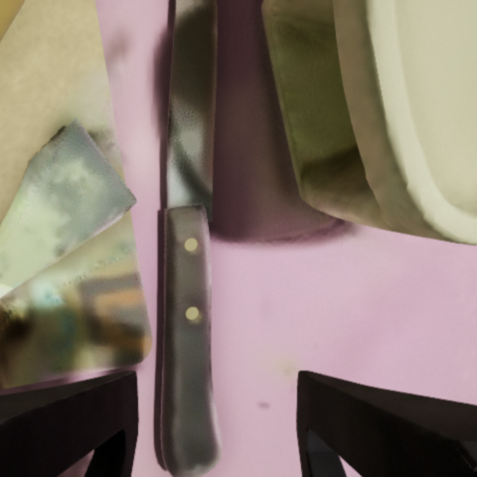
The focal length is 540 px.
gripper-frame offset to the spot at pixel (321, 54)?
Right by 1.3 inches; up by 3.3 inches; forward by 3.2 inches
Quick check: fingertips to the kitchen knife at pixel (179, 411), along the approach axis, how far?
2.8 inches
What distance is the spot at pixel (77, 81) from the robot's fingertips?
4.7 inches
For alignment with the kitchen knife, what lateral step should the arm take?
Left by 0.6 inches
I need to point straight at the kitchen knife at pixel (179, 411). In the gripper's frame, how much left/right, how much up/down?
Left by 0.6 inches; down by 1.7 inches
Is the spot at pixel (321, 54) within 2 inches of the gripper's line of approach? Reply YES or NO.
NO
